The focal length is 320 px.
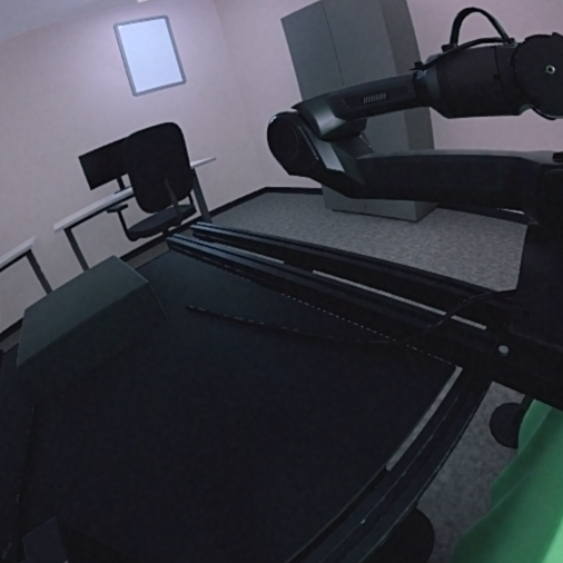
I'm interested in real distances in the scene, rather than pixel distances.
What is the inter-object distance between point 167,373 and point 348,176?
0.296 m

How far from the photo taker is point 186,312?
46.0 cm

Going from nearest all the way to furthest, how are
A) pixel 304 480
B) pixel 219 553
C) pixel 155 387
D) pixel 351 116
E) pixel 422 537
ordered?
pixel 219 553 < pixel 304 480 < pixel 351 116 < pixel 155 387 < pixel 422 537

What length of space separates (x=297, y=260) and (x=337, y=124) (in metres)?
0.265

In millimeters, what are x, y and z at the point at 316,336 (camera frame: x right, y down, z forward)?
(38, 59, 336)

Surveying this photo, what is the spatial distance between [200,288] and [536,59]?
518 millimetres

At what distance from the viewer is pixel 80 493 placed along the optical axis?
0.210m

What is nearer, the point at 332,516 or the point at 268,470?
the point at 332,516

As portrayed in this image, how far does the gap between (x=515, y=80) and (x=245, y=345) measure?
364 mm

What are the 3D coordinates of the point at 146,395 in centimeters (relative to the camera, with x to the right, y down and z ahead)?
(-15.3, 12.7, 31.9)

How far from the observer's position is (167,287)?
55.4 centimetres

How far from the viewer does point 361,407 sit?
25.0cm

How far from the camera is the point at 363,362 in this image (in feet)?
0.969

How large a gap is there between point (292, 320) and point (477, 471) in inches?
31.76

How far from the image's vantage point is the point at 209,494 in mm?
204

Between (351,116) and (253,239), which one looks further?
(253,239)

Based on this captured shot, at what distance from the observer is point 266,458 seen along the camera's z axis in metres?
0.226

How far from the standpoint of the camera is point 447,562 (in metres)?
0.486

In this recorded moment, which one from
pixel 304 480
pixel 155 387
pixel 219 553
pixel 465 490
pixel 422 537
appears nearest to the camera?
pixel 219 553

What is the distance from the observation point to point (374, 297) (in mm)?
342

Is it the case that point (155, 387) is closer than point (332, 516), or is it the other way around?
point (332, 516)

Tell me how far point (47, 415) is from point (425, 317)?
480 mm

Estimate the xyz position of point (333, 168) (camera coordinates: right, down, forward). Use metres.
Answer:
(0.050, -0.110, 0.293)
